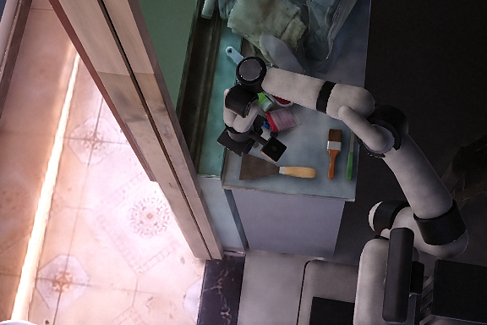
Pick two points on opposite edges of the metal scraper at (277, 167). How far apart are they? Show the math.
Real span: about 16.2 cm
Edges: (241, 167), (303, 167)
Span in pixels = 303 - 241 = 62 px
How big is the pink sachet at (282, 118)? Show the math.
Real span: about 6.9 cm
Edges: (268, 122), (292, 116)
Span in pixels = sqrt((292 - 268)^2 + (122 - 116)^2) = 25 px
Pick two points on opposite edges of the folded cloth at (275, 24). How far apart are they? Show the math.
Real span: about 20.5 cm
Edges: (234, 5), (301, 36)
Span in pixels = sqrt((301 - 234)^2 + (36 - 5)^2) = 74 px
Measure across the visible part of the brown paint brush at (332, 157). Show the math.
Real span: about 13.6 cm
Edges: (330, 179), (335, 129)
Span in pixels = sqrt((335 - 330)^2 + (179 - 129)^2) = 50 px
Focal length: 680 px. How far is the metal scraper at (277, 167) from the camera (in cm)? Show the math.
Distance from the camera = focal length * real span / span in pixels = 680 * 16.2 / 62 = 177.7 cm
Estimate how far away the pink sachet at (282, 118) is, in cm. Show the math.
Distance from the camera = focal length * real span / span in pixels = 680 * 6.9 / 25 = 187.7 cm
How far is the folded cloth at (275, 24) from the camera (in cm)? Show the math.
Distance from the camera = focal length * real span / span in pixels = 680 * 20.5 / 74 = 188.4 cm
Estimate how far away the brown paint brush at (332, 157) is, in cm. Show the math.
Distance from the camera = focal length * real span / span in pixels = 680 * 13.6 / 50 = 185.0 cm
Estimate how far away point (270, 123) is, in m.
1.815
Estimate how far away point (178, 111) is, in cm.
178.8
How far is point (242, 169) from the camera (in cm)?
178.8
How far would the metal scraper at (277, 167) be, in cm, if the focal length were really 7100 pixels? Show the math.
Distance from the camera = focal length * real span / span in pixels = 7100 * 16.2 / 62 = 1855.2 cm
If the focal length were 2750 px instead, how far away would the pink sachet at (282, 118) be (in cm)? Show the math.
Distance from the camera = focal length * real span / span in pixels = 2750 * 6.9 / 25 = 759.0 cm
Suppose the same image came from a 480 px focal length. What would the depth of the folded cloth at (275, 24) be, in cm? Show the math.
Distance from the camera = focal length * real span / span in pixels = 480 * 20.5 / 74 = 133.0 cm
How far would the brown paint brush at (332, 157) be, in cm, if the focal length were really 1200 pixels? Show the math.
Distance from the camera = focal length * real span / span in pixels = 1200 * 13.6 / 50 = 326.4 cm
